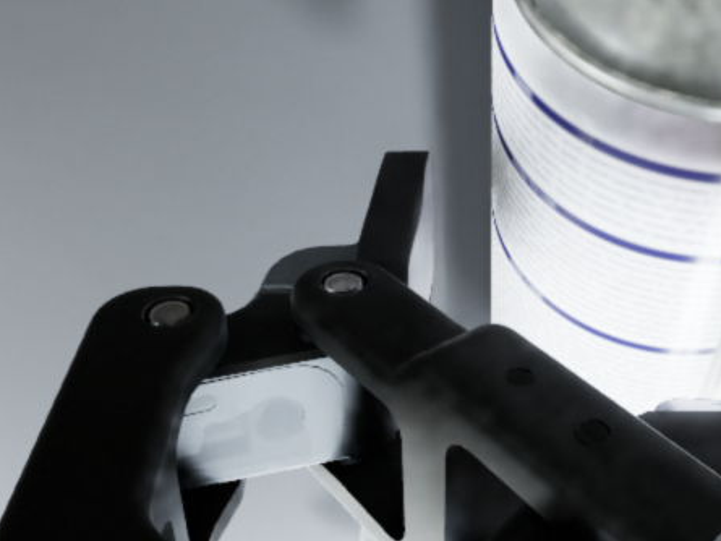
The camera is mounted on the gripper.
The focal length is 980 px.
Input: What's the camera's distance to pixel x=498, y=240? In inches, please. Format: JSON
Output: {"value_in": 6.4}
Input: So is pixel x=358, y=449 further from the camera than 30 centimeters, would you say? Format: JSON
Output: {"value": false}
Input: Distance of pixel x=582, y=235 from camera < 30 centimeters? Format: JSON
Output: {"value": true}
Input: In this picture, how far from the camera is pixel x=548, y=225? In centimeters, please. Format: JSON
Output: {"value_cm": 13.7}
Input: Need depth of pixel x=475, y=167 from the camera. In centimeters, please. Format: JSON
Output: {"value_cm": 20.9}
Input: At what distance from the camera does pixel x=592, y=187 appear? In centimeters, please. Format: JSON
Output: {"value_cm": 12.2}
